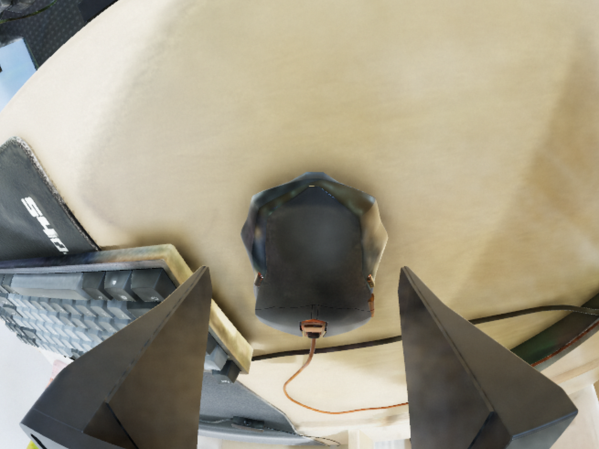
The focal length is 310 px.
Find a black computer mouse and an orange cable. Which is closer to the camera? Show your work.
Black computer mouse: at (317, 284), depth ≈ 12.4 cm
Orange cable: at (314, 344), depth ≈ 21.3 cm
Compare the depths: 12.4 < 21.3
Closer to the camera: black computer mouse
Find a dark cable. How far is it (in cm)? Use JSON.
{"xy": [523, 311], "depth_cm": 20.3}
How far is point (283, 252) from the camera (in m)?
0.121
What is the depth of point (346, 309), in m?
0.137
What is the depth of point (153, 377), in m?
0.067
